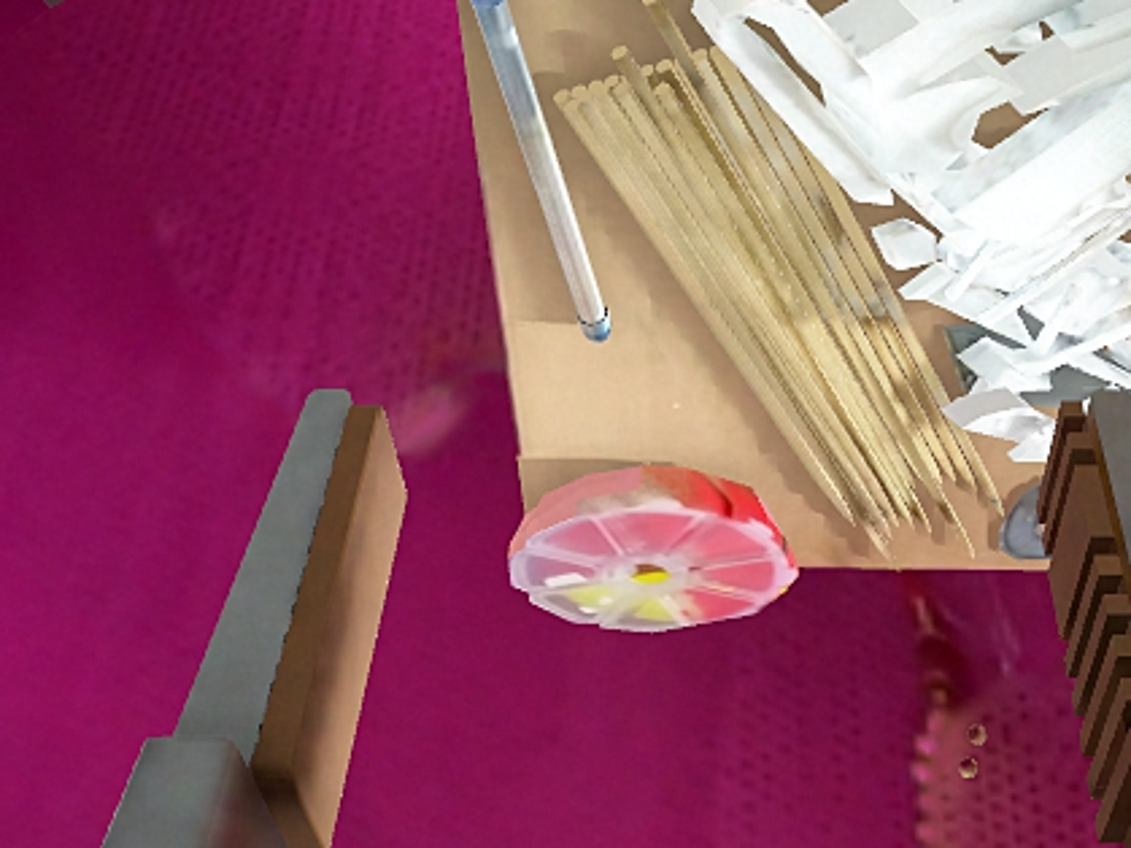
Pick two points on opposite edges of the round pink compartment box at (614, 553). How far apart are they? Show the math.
True size ~ 10.4 cm
Opposite edges: (510, 571), (779, 527)
Size in the image = sqrt((779 - 510)**2 + (571 - 527)**2) = 273 px
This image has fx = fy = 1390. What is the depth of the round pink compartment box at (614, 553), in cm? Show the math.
Distance from the camera = focal length * true size / size in the image = 1390 * 10.4 / 273 = 53.0 cm
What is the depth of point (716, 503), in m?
0.489
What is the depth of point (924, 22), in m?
0.315
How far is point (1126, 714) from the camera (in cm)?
11.0
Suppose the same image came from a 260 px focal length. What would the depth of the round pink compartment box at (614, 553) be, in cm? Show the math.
Distance from the camera = focal length * true size / size in the image = 260 * 10.4 / 273 = 9.9 cm
